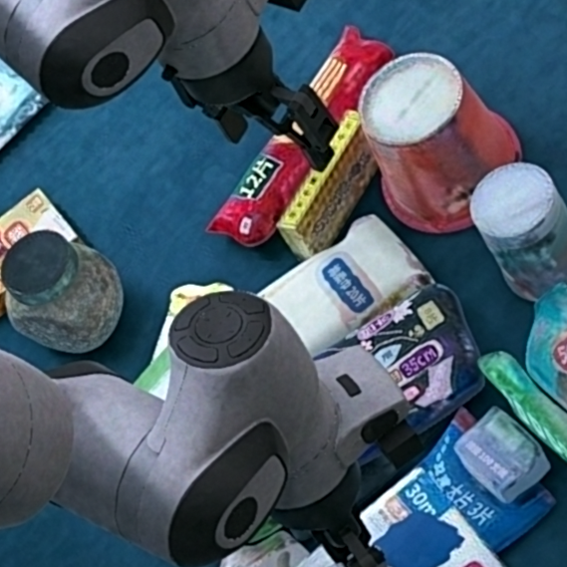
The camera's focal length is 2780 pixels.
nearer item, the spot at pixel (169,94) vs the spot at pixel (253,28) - the spot at pixel (253,28)
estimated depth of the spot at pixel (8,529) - 232 cm
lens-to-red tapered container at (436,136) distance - 222 cm
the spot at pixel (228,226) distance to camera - 235 cm
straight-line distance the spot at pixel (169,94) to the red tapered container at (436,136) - 36 cm
